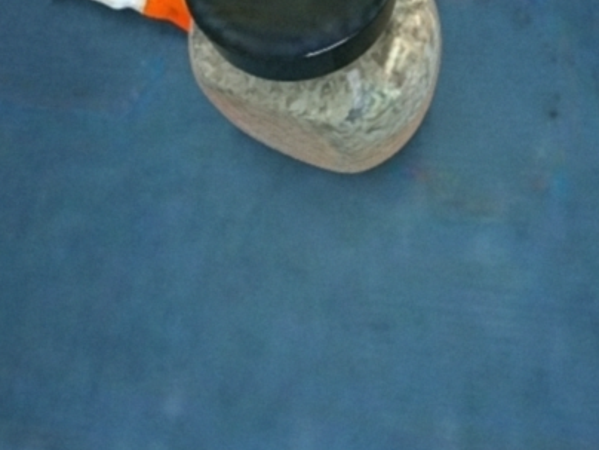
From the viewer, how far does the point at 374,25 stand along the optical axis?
0.121 m

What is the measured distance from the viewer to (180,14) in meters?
0.233

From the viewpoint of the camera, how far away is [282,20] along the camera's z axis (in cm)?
12.3

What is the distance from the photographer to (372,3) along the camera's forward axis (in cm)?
11.8

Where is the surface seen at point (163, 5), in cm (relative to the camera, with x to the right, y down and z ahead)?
(-6.9, -11.4, 23.5)

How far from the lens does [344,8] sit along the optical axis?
0.394 ft

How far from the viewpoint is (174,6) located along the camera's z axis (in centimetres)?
23.3

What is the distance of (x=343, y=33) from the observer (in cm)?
11.9

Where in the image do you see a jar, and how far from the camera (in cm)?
[375,118], 14.6 cm

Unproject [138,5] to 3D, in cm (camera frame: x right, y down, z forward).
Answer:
(-8.3, -11.6, 24.0)

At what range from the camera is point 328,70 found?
13.0cm
